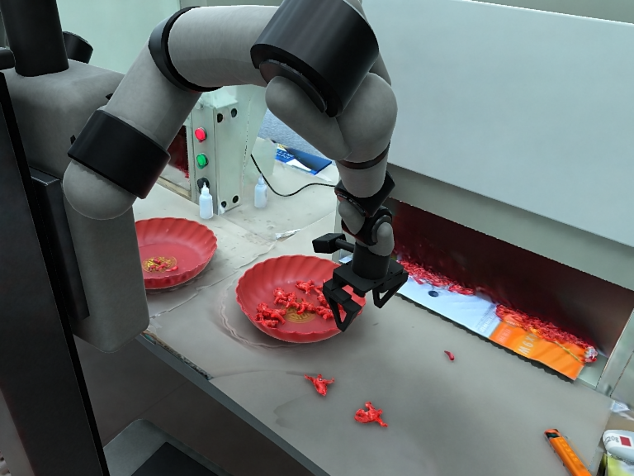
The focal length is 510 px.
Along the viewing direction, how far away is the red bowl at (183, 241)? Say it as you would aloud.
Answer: one thousand one hundred eighty-eight millimetres
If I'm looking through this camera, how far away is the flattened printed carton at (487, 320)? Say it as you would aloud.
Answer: one thousand four millimetres
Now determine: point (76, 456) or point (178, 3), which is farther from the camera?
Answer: point (178, 3)
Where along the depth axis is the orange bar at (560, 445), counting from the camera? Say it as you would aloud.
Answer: seven hundred sixty-eight millimetres
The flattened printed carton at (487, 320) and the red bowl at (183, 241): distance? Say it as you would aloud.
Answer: six hundred eighty-eight millimetres
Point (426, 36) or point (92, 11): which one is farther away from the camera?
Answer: point (92, 11)
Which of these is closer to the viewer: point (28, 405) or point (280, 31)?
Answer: point (280, 31)
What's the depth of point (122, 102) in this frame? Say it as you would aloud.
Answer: five hundred sixty-one millimetres
